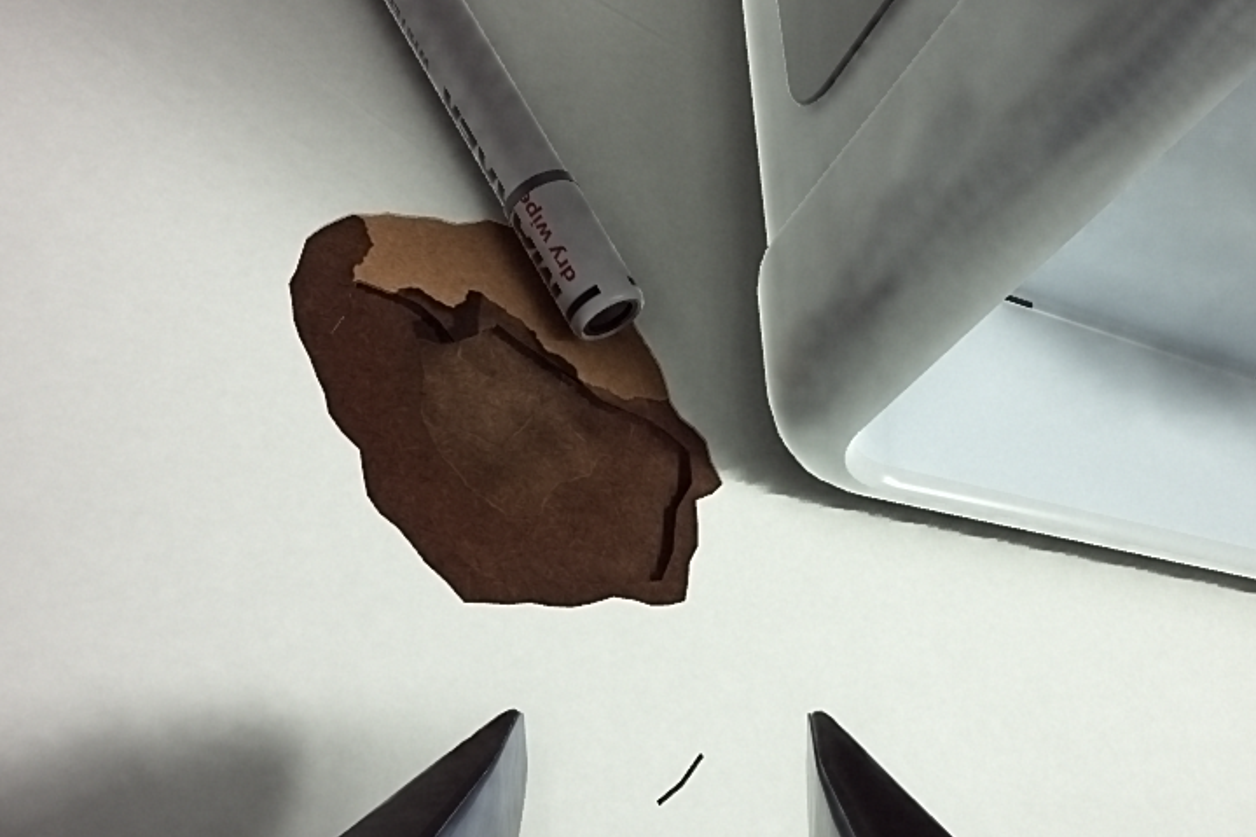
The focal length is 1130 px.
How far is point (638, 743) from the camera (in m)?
0.20
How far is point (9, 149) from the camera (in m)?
0.20
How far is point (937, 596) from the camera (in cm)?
25.1
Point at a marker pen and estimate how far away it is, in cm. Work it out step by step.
Pixel: (449, 28)
Endpoints: (446, 108), (507, 71)
Size in the image = sqrt((507 - 446)^2 + (108 - 71)^2) = 71 px
Real size: about 1.6 cm
Depth = focal length * real size / size in the image = 1130 * 1.6 / 71 = 25.5 cm
